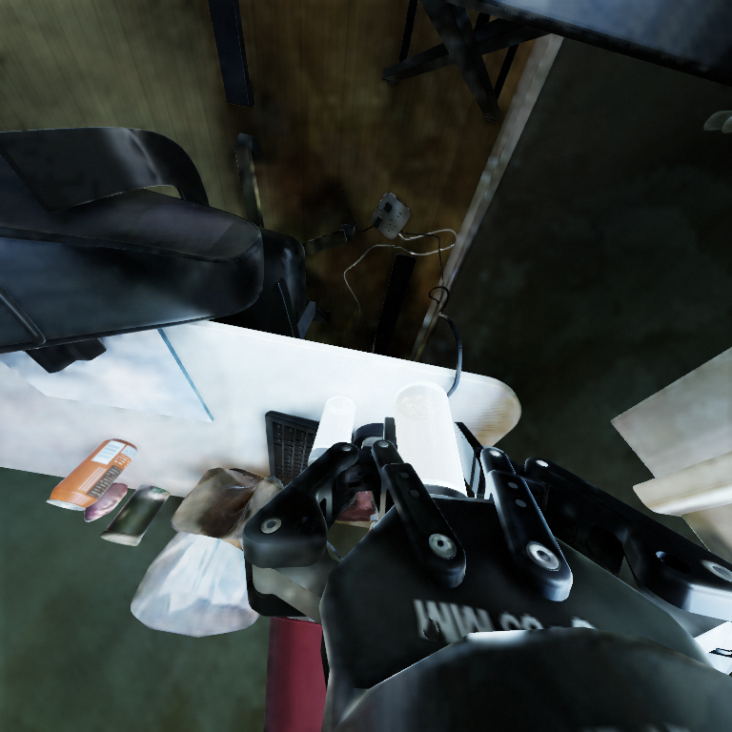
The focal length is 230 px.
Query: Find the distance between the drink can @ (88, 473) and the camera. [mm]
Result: 428 mm or so.
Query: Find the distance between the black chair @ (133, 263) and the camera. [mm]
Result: 146 mm or so.
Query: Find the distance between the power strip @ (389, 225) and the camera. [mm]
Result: 771 mm or so.
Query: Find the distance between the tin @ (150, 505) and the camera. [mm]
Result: 676 mm or so.
